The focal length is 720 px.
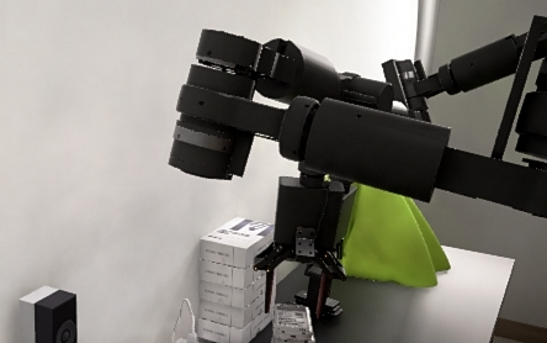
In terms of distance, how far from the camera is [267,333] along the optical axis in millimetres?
1296

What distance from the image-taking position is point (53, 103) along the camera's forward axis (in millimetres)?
802

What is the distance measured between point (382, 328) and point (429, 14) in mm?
1630

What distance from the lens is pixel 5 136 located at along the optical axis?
28.98 inches

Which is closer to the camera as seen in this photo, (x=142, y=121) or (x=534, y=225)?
(x=142, y=121)

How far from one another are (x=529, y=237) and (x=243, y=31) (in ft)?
6.623

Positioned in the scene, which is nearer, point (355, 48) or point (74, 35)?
point (74, 35)

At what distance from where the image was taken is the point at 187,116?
73.2 cm

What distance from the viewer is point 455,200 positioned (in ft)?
9.800

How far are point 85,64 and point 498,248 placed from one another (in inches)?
95.52

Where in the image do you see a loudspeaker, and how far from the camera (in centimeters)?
(52, 330), 75.4 centimeters

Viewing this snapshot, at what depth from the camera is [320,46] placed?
1638mm

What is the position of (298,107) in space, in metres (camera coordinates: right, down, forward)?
(0.023, -0.062, 0.706)

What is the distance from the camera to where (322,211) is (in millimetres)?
1082

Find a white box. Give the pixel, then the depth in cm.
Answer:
(222, 278), 120.9 cm

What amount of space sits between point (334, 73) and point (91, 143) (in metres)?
0.314

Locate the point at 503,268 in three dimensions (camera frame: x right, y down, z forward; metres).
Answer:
(0.515, 0.220, 1.702)

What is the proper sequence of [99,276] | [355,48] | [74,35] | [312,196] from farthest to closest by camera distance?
1. [355,48]
2. [312,196]
3. [99,276]
4. [74,35]

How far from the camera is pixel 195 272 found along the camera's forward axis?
1214 millimetres
